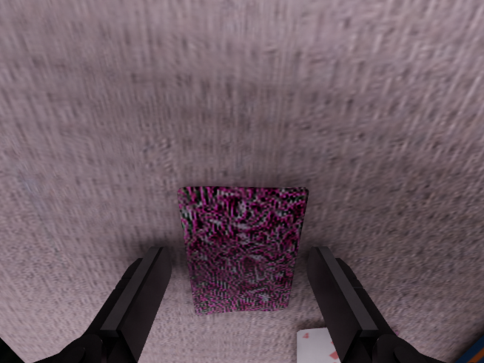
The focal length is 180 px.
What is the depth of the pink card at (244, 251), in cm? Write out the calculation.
Physical span: about 5.7 cm
Endpoints: (185, 251), (298, 251)
Apparent span = 298 - 185 = 113 px
Distance = focal length * physical span / apparent span = 180 * 5.7 / 113 = 9.1 cm
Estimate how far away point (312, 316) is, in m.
0.119
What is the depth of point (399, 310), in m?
0.116
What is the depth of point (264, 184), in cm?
7.9
